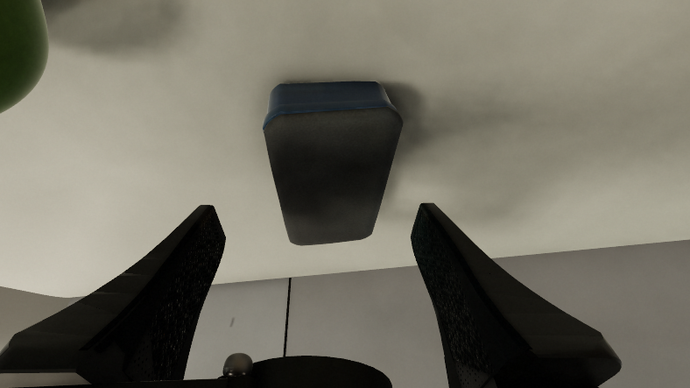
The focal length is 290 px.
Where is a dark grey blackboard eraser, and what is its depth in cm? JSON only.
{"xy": [322, 131], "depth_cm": 11.1}
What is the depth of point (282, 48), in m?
0.108
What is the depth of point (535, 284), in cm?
28.3
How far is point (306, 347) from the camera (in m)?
0.319
